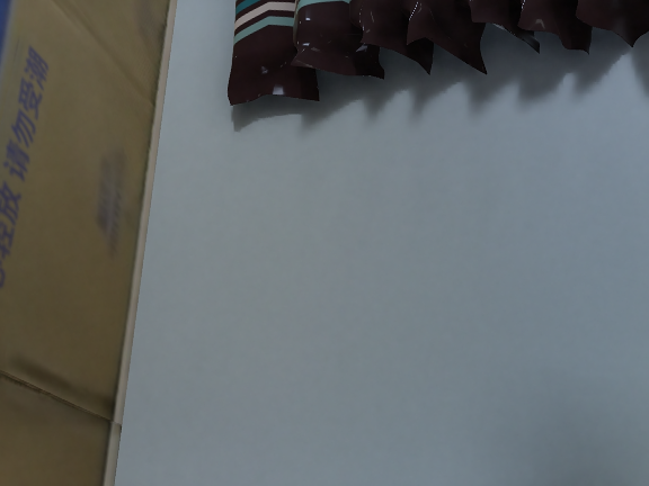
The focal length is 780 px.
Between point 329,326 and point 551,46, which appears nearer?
point 329,326

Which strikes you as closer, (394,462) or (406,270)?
(394,462)

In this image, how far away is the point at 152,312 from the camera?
294 millimetres

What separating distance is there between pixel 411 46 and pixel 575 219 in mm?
93

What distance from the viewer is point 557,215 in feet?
0.86

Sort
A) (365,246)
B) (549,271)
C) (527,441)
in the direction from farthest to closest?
(365,246) > (549,271) > (527,441)

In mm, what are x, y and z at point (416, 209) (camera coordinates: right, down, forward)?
(33, -12, 280)

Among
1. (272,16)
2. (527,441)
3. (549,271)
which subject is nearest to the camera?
(527,441)

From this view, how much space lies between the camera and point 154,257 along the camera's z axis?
0.30m

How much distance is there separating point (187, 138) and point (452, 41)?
11.5 cm

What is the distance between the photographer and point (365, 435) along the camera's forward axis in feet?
0.82

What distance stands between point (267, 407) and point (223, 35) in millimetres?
170

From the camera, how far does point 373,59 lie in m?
0.31

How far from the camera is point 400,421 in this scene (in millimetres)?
250

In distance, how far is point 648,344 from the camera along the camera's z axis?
0.24m

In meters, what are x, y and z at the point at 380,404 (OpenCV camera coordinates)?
(0.018, 0.053, 0.254)

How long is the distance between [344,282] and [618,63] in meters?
0.13

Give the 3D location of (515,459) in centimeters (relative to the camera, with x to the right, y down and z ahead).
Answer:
(5.8, 6.5, 23.5)

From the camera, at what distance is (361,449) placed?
0.25 m

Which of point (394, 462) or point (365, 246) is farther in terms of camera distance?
point (365, 246)

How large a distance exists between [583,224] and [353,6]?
11.9cm

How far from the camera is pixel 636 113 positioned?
27.1 centimetres

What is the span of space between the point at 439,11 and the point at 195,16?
12.3 cm
